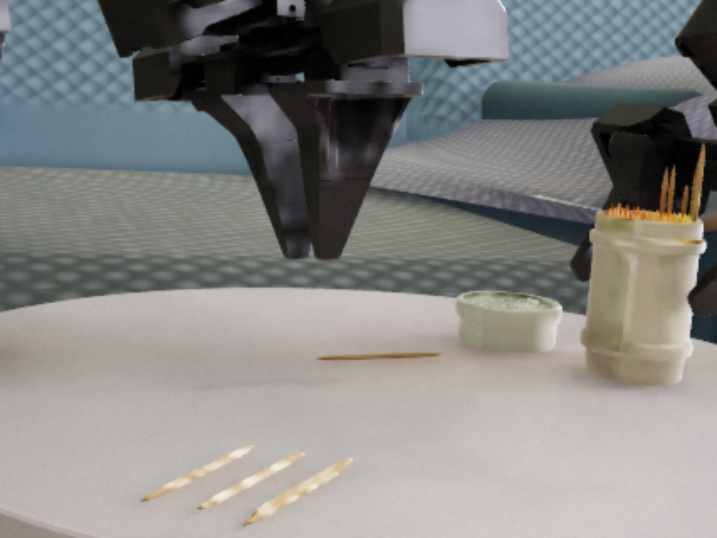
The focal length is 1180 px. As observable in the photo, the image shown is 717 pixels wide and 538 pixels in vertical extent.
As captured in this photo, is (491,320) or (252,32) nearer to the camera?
(252,32)

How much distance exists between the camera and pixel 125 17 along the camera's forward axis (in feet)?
1.447

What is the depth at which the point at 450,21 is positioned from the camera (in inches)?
16.38

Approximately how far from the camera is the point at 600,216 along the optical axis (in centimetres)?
50.4

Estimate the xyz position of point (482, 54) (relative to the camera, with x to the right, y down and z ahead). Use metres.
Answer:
(0.045, -0.077, 0.426)

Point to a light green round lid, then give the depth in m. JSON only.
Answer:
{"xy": [494, 320], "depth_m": 0.543}

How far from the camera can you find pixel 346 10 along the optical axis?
41.7 cm

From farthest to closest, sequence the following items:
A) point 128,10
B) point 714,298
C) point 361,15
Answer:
point 714,298 > point 128,10 > point 361,15

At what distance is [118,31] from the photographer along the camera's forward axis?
449 millimetres

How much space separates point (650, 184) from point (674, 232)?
0.253ft

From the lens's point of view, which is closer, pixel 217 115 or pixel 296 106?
pixel 296 106

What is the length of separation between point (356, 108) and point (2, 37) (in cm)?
27.4

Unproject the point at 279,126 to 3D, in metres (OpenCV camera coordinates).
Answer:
(-0.033, -0.060, 0.502)

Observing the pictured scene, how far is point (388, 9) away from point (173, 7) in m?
0.080

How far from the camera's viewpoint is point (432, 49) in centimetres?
41.1

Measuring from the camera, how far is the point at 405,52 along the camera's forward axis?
0.403m

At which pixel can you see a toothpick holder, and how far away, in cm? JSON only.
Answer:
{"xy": [648, 352], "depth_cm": 49.4}

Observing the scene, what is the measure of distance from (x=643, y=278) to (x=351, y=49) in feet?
0.537

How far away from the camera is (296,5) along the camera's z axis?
1.486 ft
